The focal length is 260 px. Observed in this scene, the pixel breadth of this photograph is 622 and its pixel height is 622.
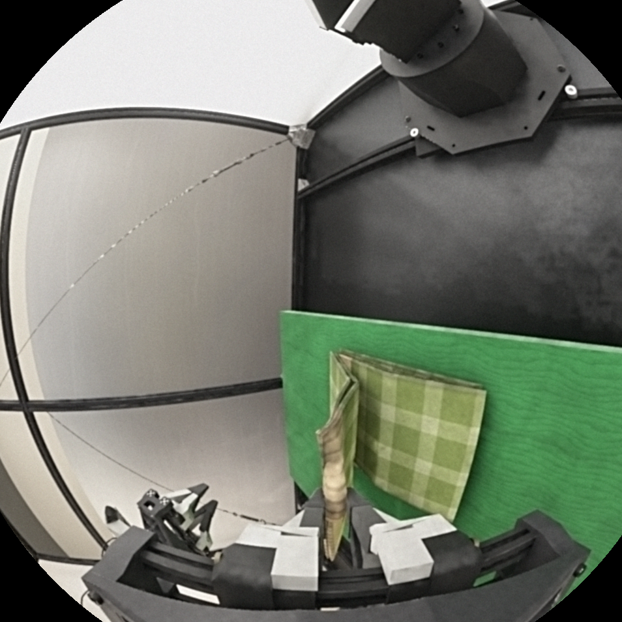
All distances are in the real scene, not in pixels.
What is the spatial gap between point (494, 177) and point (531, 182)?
4.0cm

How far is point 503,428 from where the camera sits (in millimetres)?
128

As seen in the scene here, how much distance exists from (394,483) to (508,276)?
8.56 inches

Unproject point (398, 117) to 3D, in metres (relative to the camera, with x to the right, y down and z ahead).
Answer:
(0.119, -0.273, 0.276)

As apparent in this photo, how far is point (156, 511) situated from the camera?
0.204m

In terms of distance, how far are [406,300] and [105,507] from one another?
52.8cm

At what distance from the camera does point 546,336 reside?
154mm

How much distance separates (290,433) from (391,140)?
528 millimetres

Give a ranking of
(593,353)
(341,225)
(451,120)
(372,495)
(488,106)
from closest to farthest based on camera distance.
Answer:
(593,353) < (488,106) < (451,120) < (372,495) < (341,225)

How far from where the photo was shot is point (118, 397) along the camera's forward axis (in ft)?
1.273

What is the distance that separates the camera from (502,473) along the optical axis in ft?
0.401

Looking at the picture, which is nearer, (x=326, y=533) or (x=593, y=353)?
(x=593, y=353)

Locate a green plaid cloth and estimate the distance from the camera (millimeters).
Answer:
(412, 409), 178 millimeters

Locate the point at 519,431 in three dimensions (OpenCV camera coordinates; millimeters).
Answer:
(138, 80, 117)

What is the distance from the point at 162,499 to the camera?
0.740 ft

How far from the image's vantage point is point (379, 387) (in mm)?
205

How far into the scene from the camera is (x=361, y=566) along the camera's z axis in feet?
0.238
